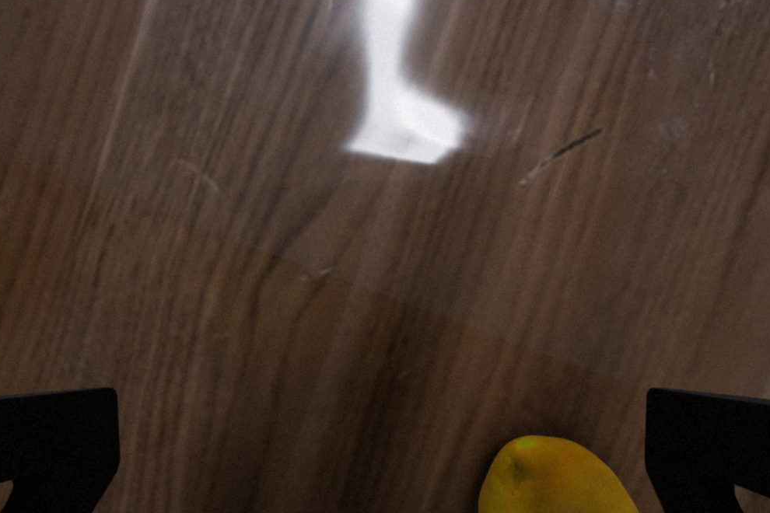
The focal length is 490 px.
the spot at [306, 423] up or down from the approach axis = down
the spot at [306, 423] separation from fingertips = 13 cm
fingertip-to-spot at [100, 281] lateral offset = 12 cm to the left
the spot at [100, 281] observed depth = 19 cm
